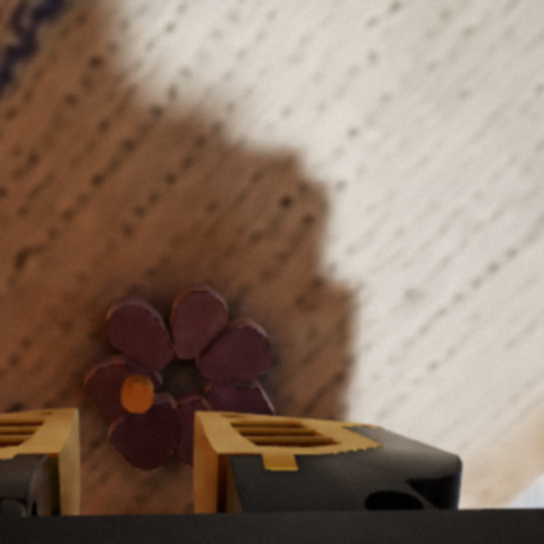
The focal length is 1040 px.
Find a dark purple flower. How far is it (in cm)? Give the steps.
Position in the image: (154, 434)
Opposite edges: (119, 453), (178, 417)
Apparent span = √((178 - 119)² + (453 - 417)²) = 69 px
Real span ≈ 1.4 cm
Distance = focal length · real span / apparent span = 1040 · 1.4 / 69 = 21.1 cm
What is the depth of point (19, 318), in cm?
19.8
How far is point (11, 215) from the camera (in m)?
0.19
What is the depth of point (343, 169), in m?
0.19
